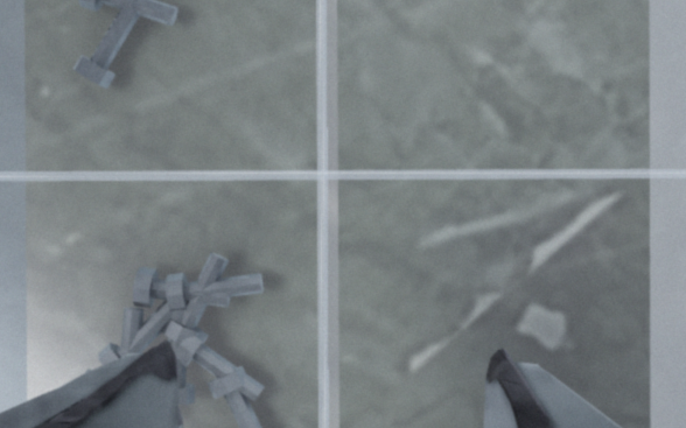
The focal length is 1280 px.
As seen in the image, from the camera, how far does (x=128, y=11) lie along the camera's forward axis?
0.638 feet

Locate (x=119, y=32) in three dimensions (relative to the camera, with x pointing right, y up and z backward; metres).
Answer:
(-0.033, 0.027, -0.195)

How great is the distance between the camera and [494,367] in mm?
125

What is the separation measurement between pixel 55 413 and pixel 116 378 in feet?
0.041

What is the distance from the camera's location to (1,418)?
0.325ft

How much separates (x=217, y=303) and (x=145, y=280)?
1.1cm

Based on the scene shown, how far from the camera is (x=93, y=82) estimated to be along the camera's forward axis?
194mm

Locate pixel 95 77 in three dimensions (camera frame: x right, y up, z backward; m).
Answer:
(-0.037, 0.020, -0.194)

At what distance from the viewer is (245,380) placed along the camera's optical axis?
0.641 feet

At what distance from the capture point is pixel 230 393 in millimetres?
195

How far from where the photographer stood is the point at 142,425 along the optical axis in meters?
0.117

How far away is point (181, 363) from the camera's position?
0.196m

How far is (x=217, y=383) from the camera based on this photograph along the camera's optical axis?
0.194 metres

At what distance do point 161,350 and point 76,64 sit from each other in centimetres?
8.0

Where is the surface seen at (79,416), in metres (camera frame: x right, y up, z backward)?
(-0.020, -0.015, -0.099)
